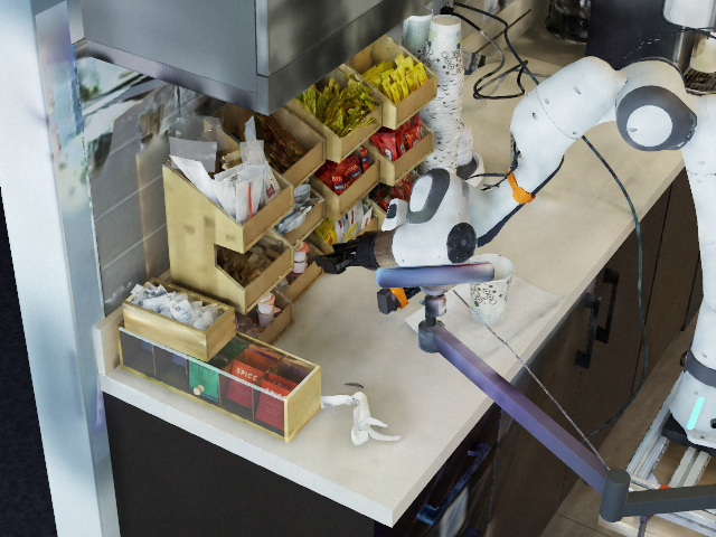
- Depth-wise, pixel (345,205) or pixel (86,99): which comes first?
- pixel (86,99)
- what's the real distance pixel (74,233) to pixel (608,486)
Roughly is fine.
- 1.0 m
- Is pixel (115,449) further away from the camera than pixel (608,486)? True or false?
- true
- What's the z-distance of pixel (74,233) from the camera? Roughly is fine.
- 2.1 m
